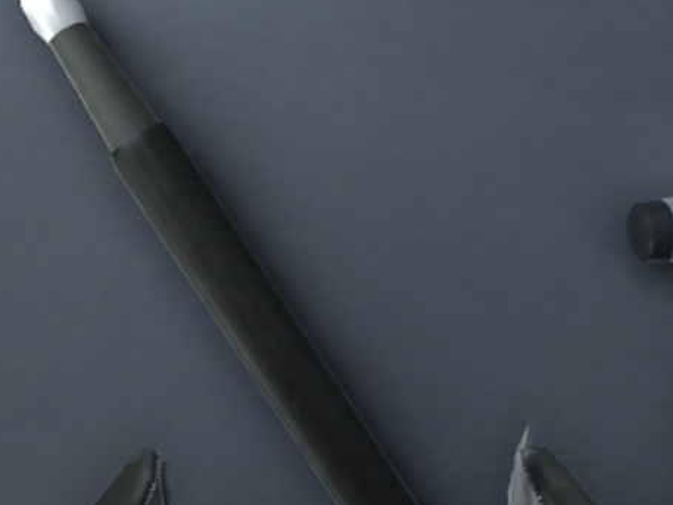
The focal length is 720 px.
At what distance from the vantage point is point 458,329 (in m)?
0.12

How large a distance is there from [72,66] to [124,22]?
13mm

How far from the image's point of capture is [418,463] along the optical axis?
0.402 feet

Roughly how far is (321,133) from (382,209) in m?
0.02

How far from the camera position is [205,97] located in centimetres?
11.4

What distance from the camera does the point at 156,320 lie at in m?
0.12

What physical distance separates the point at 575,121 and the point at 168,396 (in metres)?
0.08

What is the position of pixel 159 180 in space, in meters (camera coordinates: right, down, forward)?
(-0.026, -0.011, 0.105)

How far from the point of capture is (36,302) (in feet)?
0.39

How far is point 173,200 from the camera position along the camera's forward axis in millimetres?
105

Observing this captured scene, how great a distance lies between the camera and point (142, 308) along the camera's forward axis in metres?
0.12

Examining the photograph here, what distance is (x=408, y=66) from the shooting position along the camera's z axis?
0.11m

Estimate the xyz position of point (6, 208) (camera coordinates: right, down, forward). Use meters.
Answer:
(-0.054, -0.007, 0.116)

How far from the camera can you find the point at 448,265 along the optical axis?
118mm

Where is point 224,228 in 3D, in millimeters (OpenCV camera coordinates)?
(-17, -4, 108)

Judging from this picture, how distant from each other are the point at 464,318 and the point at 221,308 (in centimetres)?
4.0

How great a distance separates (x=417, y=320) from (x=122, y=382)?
5.0 cm

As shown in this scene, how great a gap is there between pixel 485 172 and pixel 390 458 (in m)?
0.05
